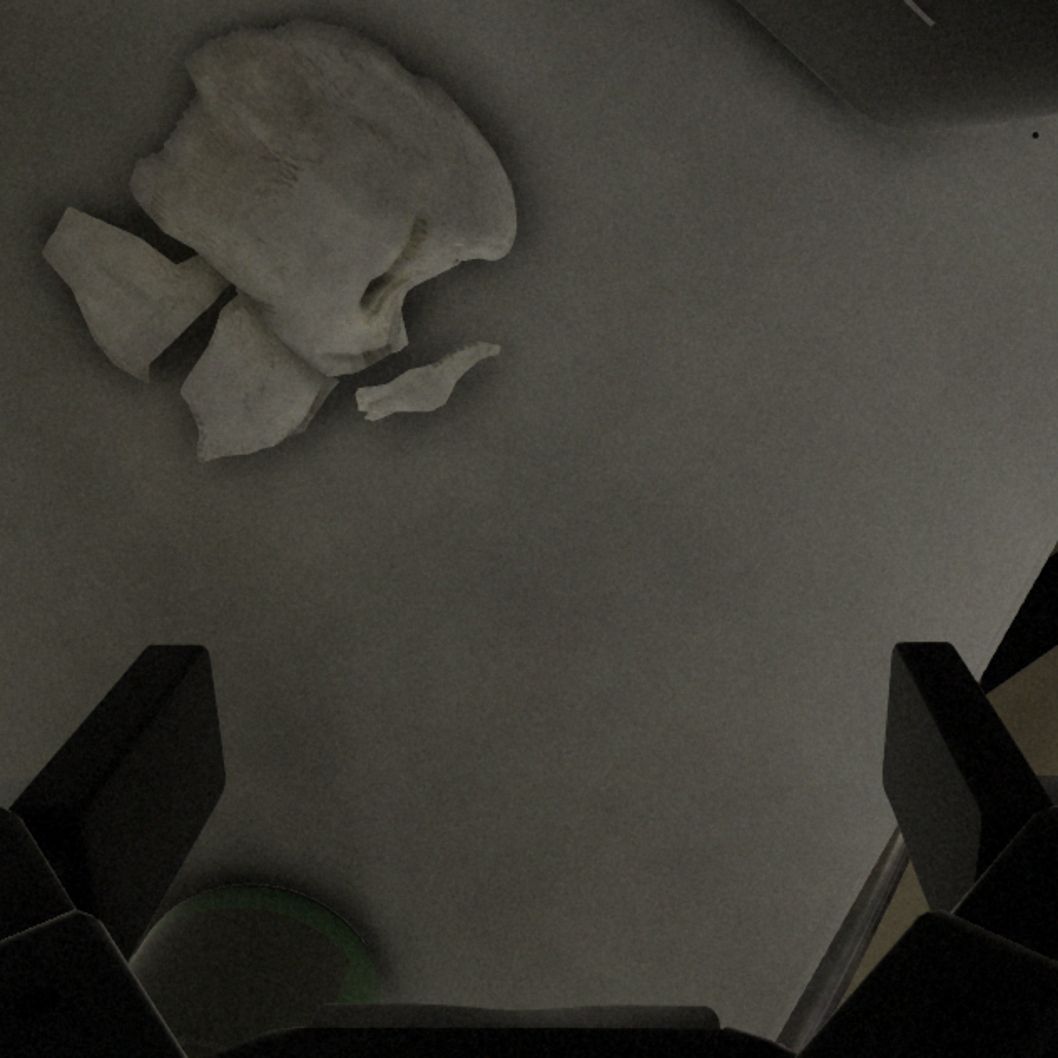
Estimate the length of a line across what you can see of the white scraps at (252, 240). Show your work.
Physical span: about 9.3 cm
Edges: (112, 362), (435, 82)
Span in the image = sqrt((435 - 112)^2 + (362 - 82)^2) = 427 px
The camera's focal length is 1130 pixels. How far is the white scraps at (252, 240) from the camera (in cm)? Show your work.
Distance = focal length * physical span / span in the image = 1130 * 9.3 / 427 = 24.6 cm
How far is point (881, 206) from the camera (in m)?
0.255
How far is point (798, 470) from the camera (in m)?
0.270
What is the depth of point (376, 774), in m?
0.288
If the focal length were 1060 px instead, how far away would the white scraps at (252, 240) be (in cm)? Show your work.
Distance = focal length * physical span / span in the image = 1060 * 9.3 / 427 = 23.1 cm
